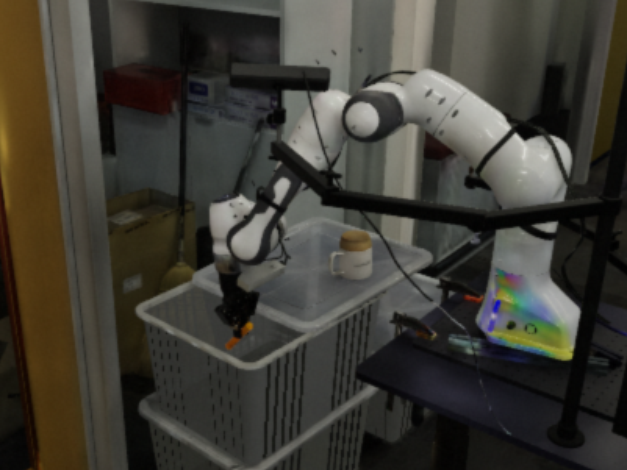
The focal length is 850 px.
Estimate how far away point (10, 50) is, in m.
1.80
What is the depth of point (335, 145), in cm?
178.6
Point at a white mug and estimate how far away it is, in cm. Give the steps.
Pixel: (352, 256)
Edges: (350, 231), (350, 279)
Size in pixels = 279 - 231 = 48 px
Actual size: about 13.1 cm
Distance from the camera = focal length * actual size / size in pixels = 850 * 13.1 / 48 = 232.0 cm
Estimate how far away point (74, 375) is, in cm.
220.2
